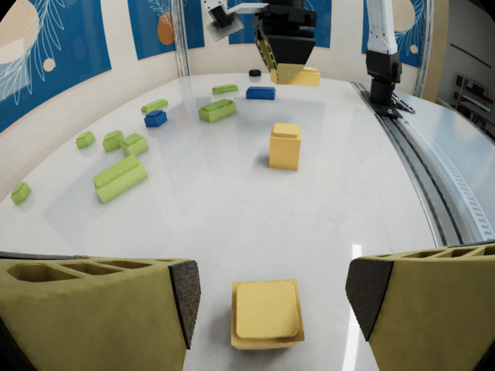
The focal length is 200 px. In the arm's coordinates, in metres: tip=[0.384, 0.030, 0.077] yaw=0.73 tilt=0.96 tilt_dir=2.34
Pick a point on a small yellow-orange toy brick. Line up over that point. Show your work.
Small yellow-orange toy brick: at (277, 300)
Spot straight below the gripper: (271, 301)
Gap right in the image ≈ 0.003 m
Gap up in the image ≈ 0.000 m
Image right, in the arm's axes = (cos(yaw), sin(yaw)) = (cos(0.73), sin(0.73)) = (0.745, 0.667)
Image up, in the arm's axes = (-sin(yaw), cos(yaw)) = (-0.667, 0.745)
Move = gap right · image right + gap up · image up = 0.003 · (0.745, 0.667) + 0.000 · (-0.667, 0.745) = (0.002, 0.002) m
Goal = tip + move = (0.384, 0.030) + (0.002, 0.002) = (0.386, 0.032) m
Distance to move = √(0.002² + 0.002²) = 0.003 m
Lined up before moving (within 0.02 m)? 0.003 < 0.02, so yes
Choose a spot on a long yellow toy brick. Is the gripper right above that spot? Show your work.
Long yellow toy brick: at (305, 78)
Spot straight below the gripper: (271, 301)
Gap right in the image ≈ 0.070 m
Gap up in the image ≈ 0.252 m
Image right, in the arm's axes = (cos(yaw), sin(yaw)) = (cos(0.73), sin(0.73)) = (0.745, 0.667)
Image up, in the arm's axes = (-sin(yaw), cos(yaw)) = (-0.667, 0.745)
Move = gap right · image right + gap up · image up = 0.070 · (0.745, 0.667) + 0.252 · (-0.667, 0.745) = (-0.116, 0.234) m
Goal = tip + move = (0.384, 0.030) + (-0.116, 0.234) = (0.268, 0.264) m
Distance to move = √((-0.116)² + 0.234²) = 0.261 m
Lined up (within 0.02 m)? 0.261 ≥ 0.02, so no
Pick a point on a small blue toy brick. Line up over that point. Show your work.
Small blue toy brick: at (150, 121)
Spot straight below the gripper: (271, 301)
Gap right in the image ≈ -0.196 m
Gap up in the image ≈ 0.311 m
Image right, in the arm's axes = (cos(yaw), sin(yaw)) = (cos(0.73), sin(0.73)) = (0.745, 0.667)
Image up, in the arm's axes = (-sin(yaw), cos(yaw)) = (-0.667, 0.745)
Move = gap right · image right + gap up · image up = -0.196 · (0.745, 0.667) + 0.311 · (-0.667, 0.745) = (-0.353, 0.101) m
Goal = tip + move = (0.384, 0.030) + (-0.353, 0.101) = (0.031, 0.131) m
Distance to move = √((-0.353)² + 0.101²) = 0.367 m
Lined up before moving (within 0.02 m)? 0.367 ≥ 0.02, so no
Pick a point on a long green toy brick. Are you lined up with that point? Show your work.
Long green toy brick: at (117, 180)
Spot straight below the gripper: (271, 301)
Gap right in the image ≈ -0.157 m
Gap up in the image ≈ 0.126 m
Image right, in the arm's axes = (cos(yaw), sin(yaw)) = (cos(0.73), sin(0.73)) = (0.745, 0.667)
Image up, in the arm's axes = (-sin(yaw), cos(yaw)) = (-0.667, 0.745)
Move = gap right · image right + gap up · image up = -0.157 · (0.745, 0.667) + 0.126 · (-0.667, 0.745) = (-0.201, -0.011) m
Goal = tip + move = (0.384, 0.030) + (-0.201, -0.011) = (0.183, 0.019) m
Distance to move = √((-0.201)² + (-0.011)²) = 0.201 m
Lined up (within 0.02 m)? 0.201 ≥ 0.02, so no
